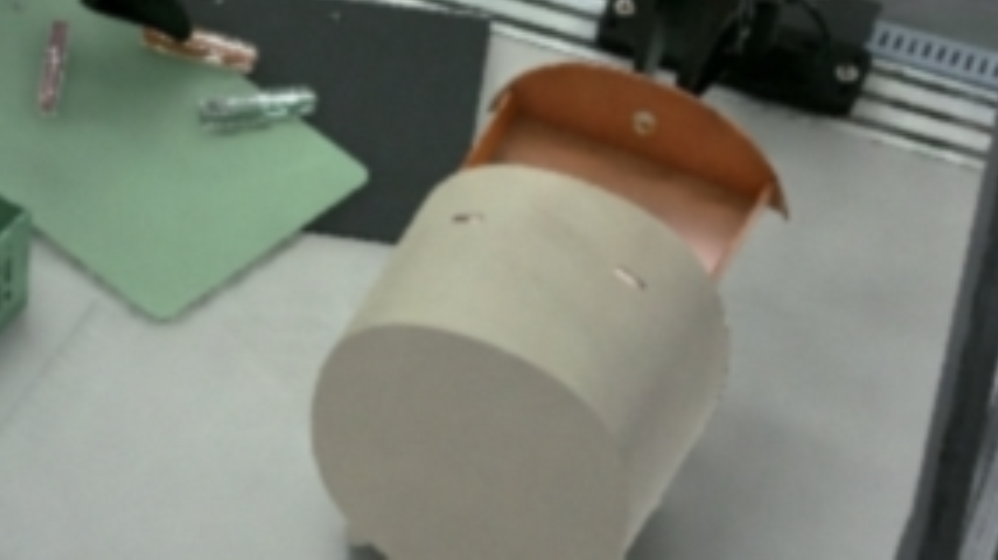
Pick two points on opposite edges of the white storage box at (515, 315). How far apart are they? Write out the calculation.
True span ≈ 23.5 cm
Opposite edges: (398, 245), (703, 428)
Apparent span = √((703 − 398)² + (428 − 245)²) = 356 px
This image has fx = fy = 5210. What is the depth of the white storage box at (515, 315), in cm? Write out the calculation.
Depth = focal length × true span ÷ apparent span = 5210 × 23.5 ÷ 356 = 343.9 cm
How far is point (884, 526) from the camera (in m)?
3.546
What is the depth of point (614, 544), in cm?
334.8
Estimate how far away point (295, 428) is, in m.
3.570
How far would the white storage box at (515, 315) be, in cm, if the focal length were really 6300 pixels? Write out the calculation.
Depth = focal length × true span ÷ apparent span = 6300 × 23.5 ÷ 356 = 415.9 cm
